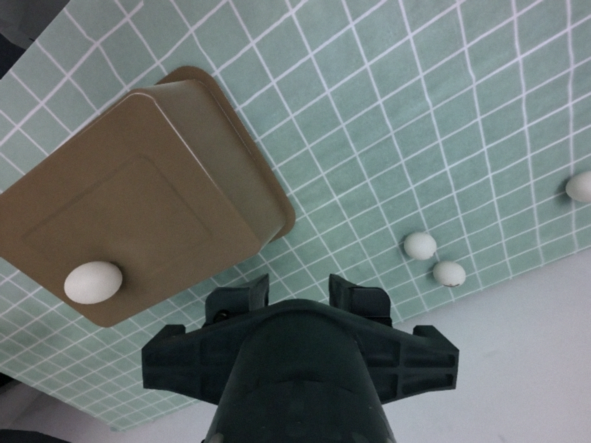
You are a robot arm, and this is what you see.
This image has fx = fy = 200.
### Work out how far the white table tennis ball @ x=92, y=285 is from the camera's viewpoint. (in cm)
18.3

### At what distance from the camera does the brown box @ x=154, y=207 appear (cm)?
18.8

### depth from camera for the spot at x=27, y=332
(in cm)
38.4

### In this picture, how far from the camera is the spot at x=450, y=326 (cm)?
33.9

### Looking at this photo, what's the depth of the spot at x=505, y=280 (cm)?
34.3

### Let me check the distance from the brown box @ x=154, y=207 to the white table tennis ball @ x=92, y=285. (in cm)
8.9

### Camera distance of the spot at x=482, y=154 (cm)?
25.7

